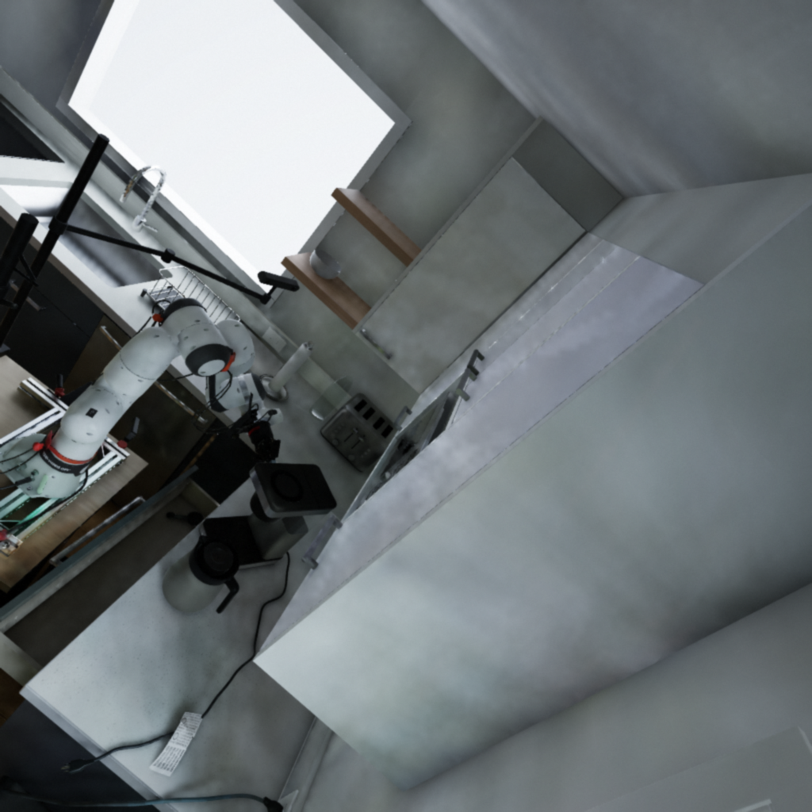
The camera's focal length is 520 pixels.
Width-wise, the cabinet door seen at (523, 237) comes in at 0.38 m.
The estimate for the length of the cabinet door seen at (523, 237) is 0.91 m.
The distance from the toaster seen at (360, 433) to the cabinet door seen at (523, 237) is 1.09 m.
